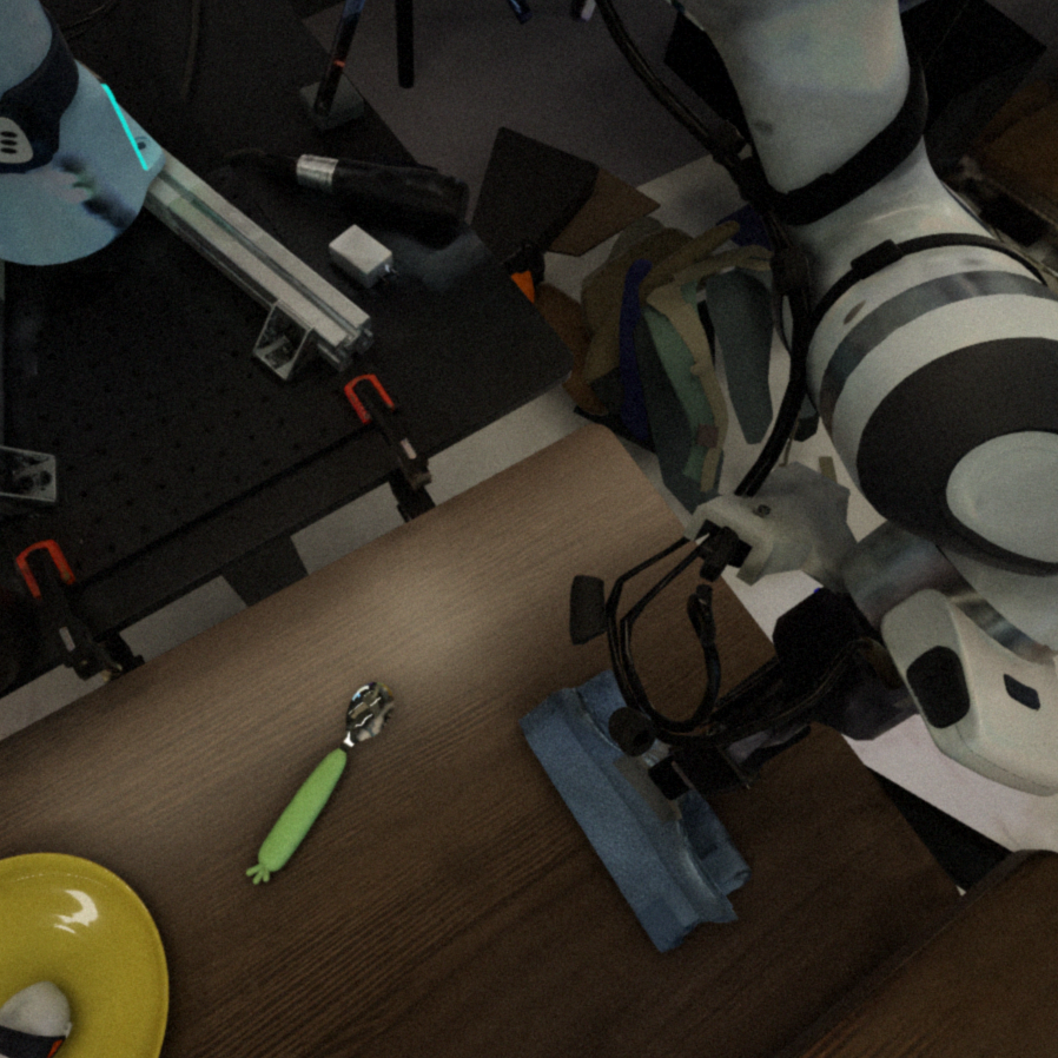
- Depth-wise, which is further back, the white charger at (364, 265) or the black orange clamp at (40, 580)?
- the white charger
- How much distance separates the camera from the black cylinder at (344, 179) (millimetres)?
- 715 millimetres
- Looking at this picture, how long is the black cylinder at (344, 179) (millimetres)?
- 197 millimetres
